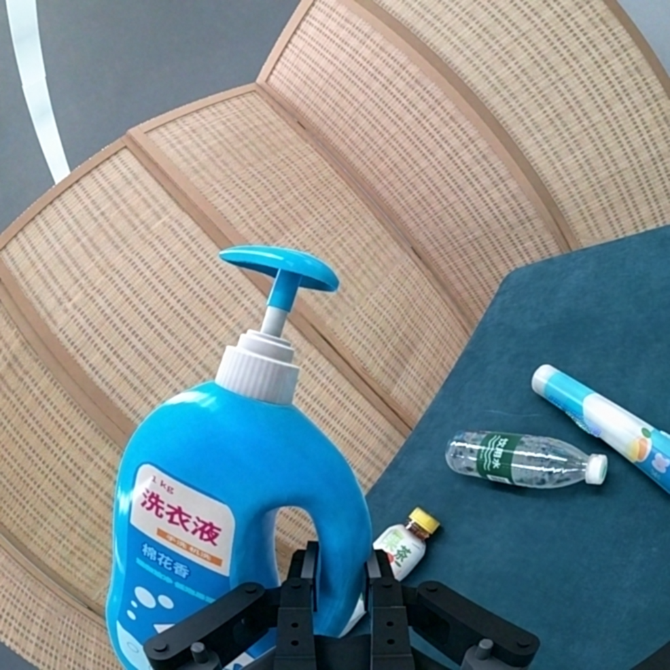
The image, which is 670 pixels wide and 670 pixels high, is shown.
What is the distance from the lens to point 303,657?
65 millimetres

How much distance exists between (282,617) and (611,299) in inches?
25.14

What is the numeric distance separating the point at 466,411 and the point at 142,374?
2.169ft

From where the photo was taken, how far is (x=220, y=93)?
817 millimetres

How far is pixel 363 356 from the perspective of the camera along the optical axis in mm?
904

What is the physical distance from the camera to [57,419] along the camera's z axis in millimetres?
539

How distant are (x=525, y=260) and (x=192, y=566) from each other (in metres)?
1.049

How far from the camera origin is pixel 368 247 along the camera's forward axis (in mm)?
1004

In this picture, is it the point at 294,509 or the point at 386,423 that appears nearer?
the point at 294,509

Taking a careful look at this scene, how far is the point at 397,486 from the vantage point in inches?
20.64

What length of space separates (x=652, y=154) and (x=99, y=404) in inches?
55.13

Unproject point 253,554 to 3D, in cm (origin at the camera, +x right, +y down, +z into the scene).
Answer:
(-3.5, 9.4, 11.8)

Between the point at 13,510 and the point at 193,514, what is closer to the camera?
the point at 193,514

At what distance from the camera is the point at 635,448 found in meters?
0.230

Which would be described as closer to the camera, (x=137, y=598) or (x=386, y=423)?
(x=137, y=598)

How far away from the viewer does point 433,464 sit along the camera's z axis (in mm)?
507

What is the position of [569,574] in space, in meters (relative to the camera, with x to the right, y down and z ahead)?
(0.240, 0.244, 0.216)
